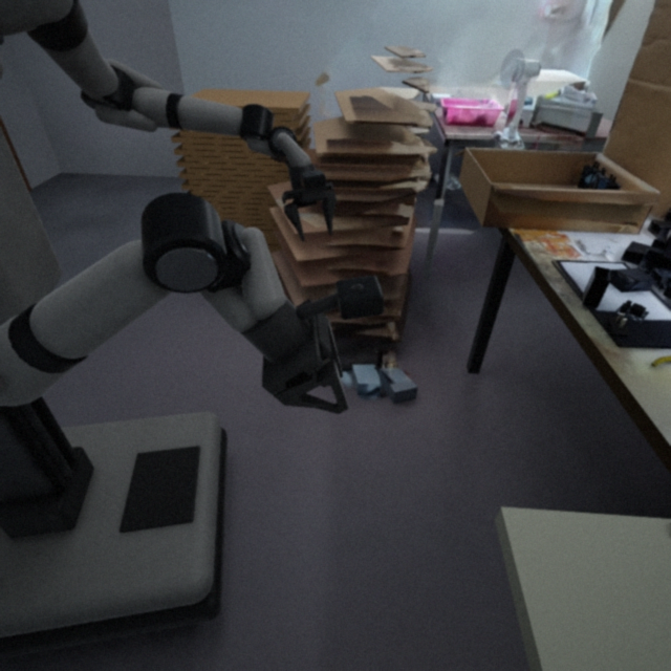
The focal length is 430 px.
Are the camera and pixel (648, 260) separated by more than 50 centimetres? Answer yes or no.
yes
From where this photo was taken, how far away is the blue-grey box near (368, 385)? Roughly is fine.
The depth is 146 centimetres.
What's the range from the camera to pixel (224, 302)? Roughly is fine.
40 centimetres.
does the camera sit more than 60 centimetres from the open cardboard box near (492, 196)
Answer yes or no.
yes
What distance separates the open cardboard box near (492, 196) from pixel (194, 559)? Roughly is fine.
Around 96 centimetres, point to point.
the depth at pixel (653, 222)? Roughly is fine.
92 centimetres or so.
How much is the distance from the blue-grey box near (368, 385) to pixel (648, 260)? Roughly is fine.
I'd say 88 centimetres.
